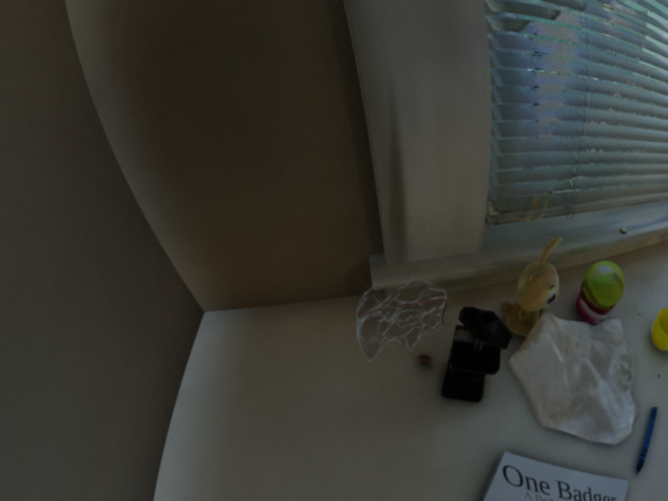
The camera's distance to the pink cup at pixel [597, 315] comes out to 10.6in.
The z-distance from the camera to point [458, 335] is 10.2in.
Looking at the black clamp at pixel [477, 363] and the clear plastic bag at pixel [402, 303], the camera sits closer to the black clamp.
